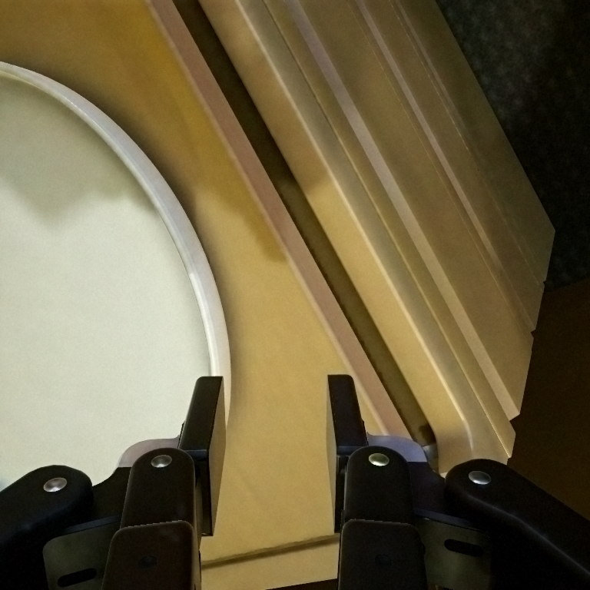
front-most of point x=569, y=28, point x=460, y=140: point x=460, y=140
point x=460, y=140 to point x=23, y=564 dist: 48.1 cm
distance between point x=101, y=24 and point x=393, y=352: 18.9 cm
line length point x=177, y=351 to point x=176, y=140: 9.4 cm
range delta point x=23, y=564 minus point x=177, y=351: -15.3 cm
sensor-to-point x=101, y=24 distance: 23.3 cm
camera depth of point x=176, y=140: 23.4 cm
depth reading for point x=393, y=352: 25.5 cm
